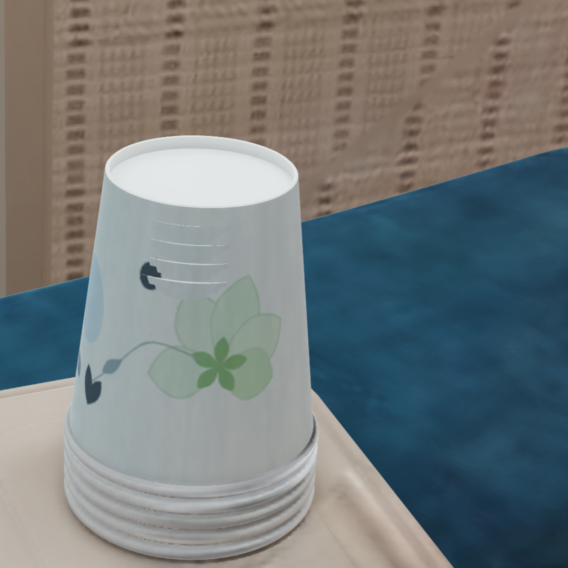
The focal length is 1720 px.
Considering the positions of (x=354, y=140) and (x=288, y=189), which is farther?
(x=354, y=140)

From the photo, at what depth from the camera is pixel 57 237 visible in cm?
111.5

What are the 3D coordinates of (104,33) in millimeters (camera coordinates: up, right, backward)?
(155, -111, -1064)

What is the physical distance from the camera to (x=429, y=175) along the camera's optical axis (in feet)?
3.989

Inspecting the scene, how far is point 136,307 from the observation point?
0.439 m

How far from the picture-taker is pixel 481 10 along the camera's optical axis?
117.3 cm

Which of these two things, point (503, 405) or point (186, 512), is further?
point (503, 405)

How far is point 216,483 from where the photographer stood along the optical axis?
0.452 metres

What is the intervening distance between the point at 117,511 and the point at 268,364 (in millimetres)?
57

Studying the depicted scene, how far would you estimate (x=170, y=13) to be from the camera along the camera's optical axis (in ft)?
3.532

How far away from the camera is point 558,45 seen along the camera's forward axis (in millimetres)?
1213

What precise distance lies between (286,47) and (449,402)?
526mm

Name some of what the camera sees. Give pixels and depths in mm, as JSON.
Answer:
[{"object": "paper cup", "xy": [233, 414], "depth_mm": 447}]

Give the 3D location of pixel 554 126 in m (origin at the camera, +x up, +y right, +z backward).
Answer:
(0.113, 0.195, -1.244)

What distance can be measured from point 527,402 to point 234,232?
0.241 meters

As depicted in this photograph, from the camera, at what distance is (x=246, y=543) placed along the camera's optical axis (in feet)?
1.520

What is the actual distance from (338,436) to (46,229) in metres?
0.610
